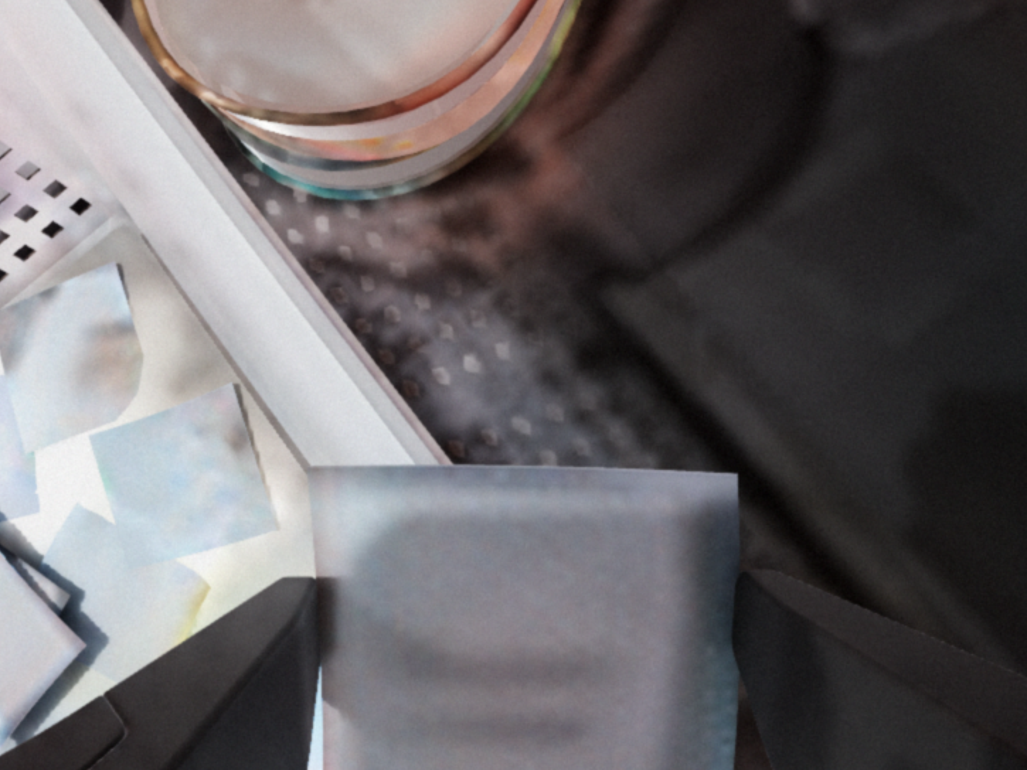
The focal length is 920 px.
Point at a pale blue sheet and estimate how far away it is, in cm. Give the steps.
Pixel: (189, 486)
Edges: (109, 501), (254, 456)
Apparent span = √((254 - 109)² + (501 - 456)²) = 152 px
Real span ≈ 5.0 cm
Distance from the camera = focal length × real span / apparent span = 920 × 5.0 / 152 = 30.3 cm
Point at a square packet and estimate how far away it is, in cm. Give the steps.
Pixel: (431, 656)
Edges: (320, 647), (732, 646)
Apparent span = √((732 - 320)² + (647 - 646)²) = 412 px
Real span ≈ 4.8 cm
Distance from the camera = focal length × real span / apparent span = 920 × 4.8 / 412 = 10.7 cm
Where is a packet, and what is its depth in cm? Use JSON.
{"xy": [20, 639], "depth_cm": 28.3}
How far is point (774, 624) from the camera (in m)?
0.094
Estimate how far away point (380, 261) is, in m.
0.292
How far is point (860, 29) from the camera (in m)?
0.273
